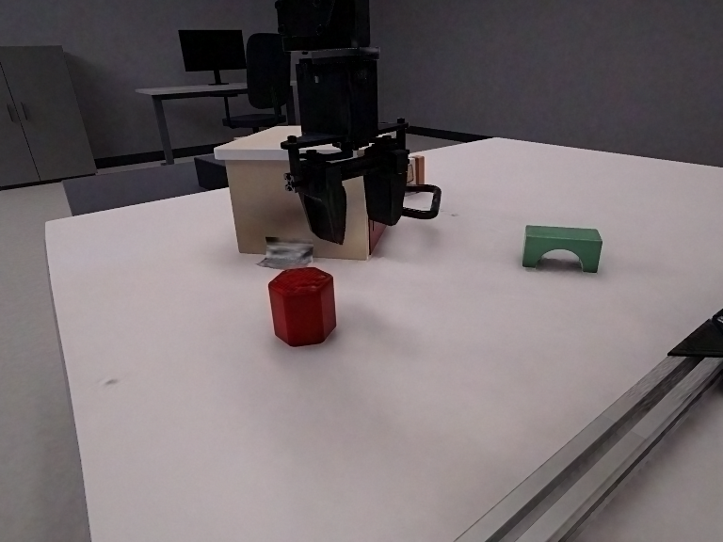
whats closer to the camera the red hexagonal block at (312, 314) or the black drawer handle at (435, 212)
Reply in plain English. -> Pretty sure it's the red hexagonal block.
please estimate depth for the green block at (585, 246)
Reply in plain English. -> It's 37.9 centimetres away.
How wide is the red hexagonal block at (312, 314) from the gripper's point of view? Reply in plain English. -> Approximately 4.3 centimetres.
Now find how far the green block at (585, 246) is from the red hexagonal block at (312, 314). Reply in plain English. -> roughly 24.1 centimetres
